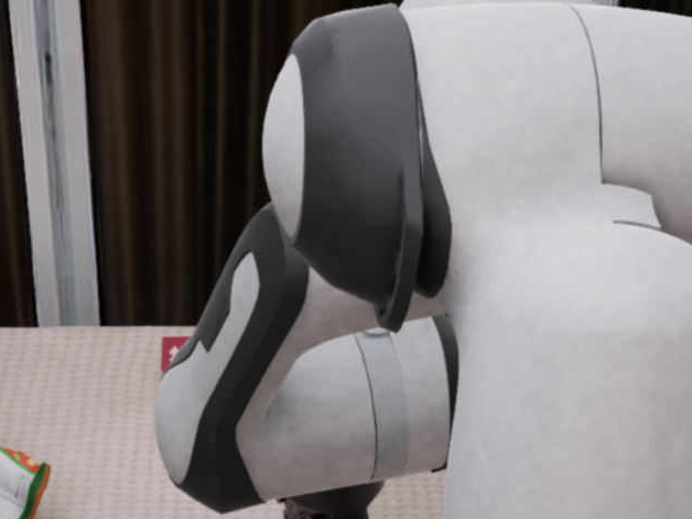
camera distance difference pixel (108, 92) vs pixel (669, 349): 93.6 cm.
pixel (108, 92)–pixel (537, 206) distance: 93.0 cm.
depth reading for pixel (411, 179): 59.2 cm.
camera range to pixel (326, 246): 61.7 cm.
estimated depth of pixel (537, 206): 59.9 cm.
measured depth of pixel (505, 501): 56.5 cm.
